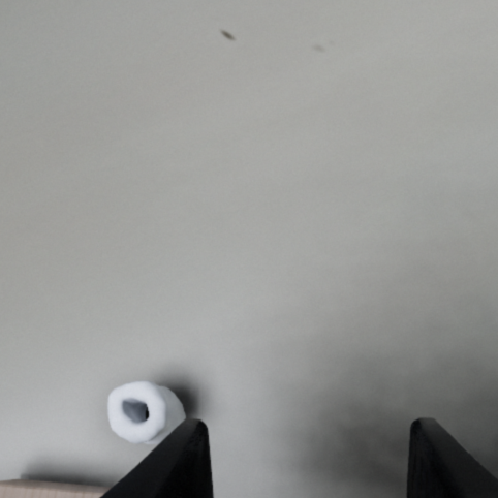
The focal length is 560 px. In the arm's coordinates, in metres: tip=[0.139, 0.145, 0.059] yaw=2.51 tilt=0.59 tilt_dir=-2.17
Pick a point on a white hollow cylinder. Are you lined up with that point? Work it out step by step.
White hollow cylinder: at (147, 395)
Spot straight below the gripper: (317, 452)
Offset right in the picture ≈ -0.050 m
Offset up in the picture ≈ 0.017 m
Picture right, in the arm's axes = (cos(yaw), sin(yaw)) = (cos(2.51), sin(2.51)) = (-0.807, 0.590)
Picture up, in the arm's axes = (-sin(yaw), cos(yaw)) = (-0.590, -0.807)
Move = offset right × picture right + offset up × picture up = -0.050 × (-0.807, 0.590) + 0.017 × (-0.590, -0.807) = (0.030, -0.043) m
Target = tip + move = (0.139, 0.145) + (0.030, -0.043) = (0.169, 0.102) m
Distance to move = √(0.030² + (-0.043)²) = 0.052 m
Lined up (within 0.02 m)? 0.052 ≥ 0.02, so no
